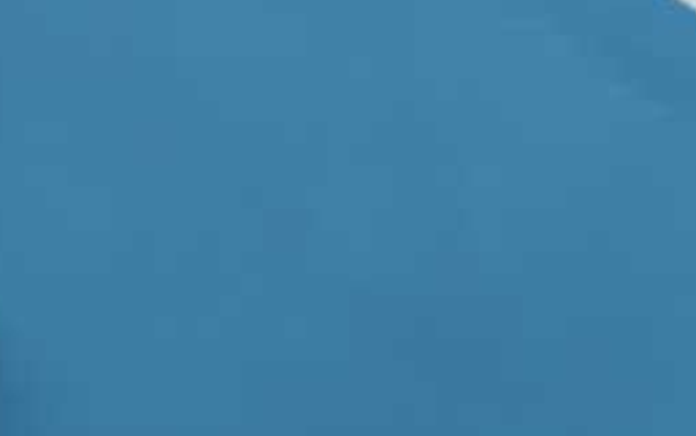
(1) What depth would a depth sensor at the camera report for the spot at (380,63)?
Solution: 94 mm
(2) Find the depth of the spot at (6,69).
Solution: 94 mm
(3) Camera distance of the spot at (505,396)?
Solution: 96 mm
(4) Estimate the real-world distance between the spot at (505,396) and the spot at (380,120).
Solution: 20 mm
